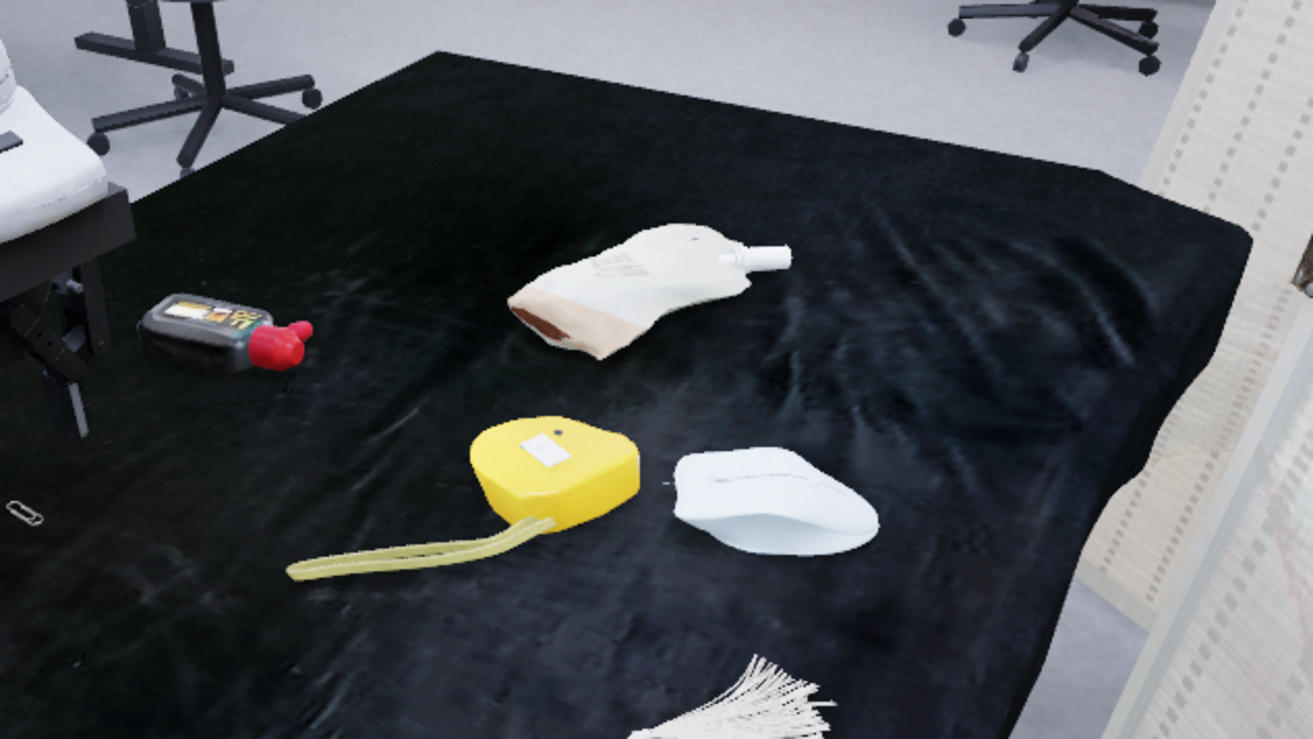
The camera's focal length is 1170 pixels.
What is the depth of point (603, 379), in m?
0.750
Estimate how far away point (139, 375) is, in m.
0.758
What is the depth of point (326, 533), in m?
0.629
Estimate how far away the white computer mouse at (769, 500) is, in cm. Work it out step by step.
Physical size: about 10.1 cm
Edges: (677, 500), (863, 500)
Size in the image = 863 - 677 = 186 px
Distance from the camera = focal length * physical size / size in the image = 1170 * 10.1 / 186 = 63.5 cm
